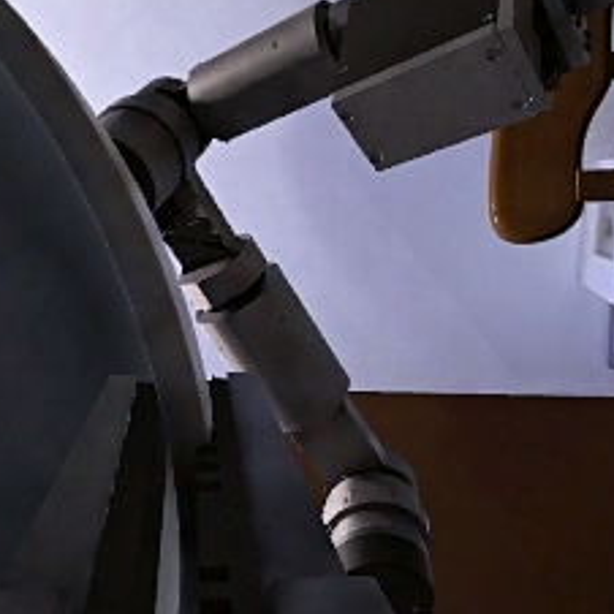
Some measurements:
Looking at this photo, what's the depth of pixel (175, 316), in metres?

0.071

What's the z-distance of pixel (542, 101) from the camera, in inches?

13.0

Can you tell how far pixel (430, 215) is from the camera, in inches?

79.7

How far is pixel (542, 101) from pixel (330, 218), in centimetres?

171.6

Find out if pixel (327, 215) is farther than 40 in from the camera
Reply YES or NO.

YES

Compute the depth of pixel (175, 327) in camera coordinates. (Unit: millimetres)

71

